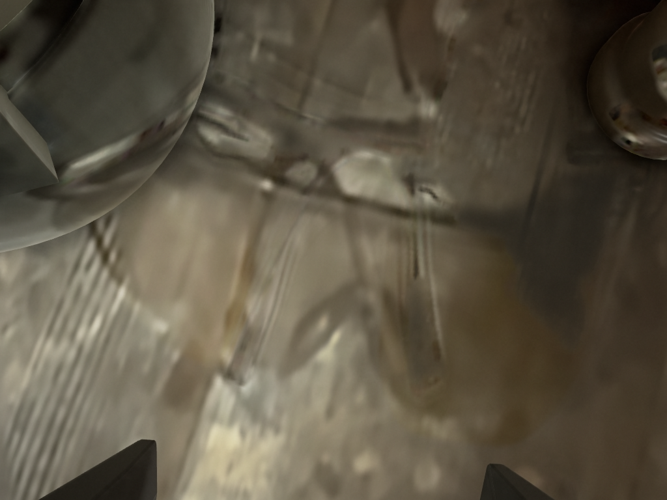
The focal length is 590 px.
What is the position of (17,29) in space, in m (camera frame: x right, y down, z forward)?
(-0.056, -0.039, 0.103)

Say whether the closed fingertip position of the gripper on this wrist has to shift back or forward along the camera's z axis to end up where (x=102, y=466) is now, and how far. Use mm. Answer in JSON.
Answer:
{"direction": "back", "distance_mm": 21}

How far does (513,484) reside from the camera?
3.81 inches

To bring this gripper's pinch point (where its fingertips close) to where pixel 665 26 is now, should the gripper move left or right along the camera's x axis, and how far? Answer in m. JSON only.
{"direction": "right", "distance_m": 0.097}

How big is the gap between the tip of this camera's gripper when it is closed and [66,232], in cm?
11.3

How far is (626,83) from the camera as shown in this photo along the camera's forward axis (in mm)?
185

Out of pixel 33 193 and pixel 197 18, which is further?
pixel 197 18

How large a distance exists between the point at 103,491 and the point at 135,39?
9.9 centimetres

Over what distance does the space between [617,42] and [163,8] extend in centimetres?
14.3

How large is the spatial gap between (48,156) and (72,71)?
1.9cm

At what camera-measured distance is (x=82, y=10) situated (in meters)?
0.113

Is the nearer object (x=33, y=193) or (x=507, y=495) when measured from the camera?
(x=507, y=495)

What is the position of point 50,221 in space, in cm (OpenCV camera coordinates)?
(-7.8, -0.8, 16.2)

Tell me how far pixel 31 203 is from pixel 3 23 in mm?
90

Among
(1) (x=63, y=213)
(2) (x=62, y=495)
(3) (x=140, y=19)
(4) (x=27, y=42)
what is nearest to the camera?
(2) (x=62, y=495)

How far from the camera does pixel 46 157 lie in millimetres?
124

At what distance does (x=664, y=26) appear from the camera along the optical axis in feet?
0.548

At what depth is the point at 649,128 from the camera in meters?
0.187

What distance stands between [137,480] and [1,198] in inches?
3.10

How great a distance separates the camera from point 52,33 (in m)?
0.112

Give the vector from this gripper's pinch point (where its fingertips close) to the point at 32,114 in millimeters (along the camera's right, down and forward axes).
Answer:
(-59, -71, 9)

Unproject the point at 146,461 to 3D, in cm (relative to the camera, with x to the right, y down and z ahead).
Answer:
(-3.2, 3.6, 10.0)

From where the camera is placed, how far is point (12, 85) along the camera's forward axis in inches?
4.36

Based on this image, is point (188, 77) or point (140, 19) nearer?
point (140, 19)

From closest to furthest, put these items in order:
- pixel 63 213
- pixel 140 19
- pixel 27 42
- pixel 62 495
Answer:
pixel 62 495
pixel 27 42
pixel 140 19
pixel 63 213

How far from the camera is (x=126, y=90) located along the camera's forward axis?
141 mm
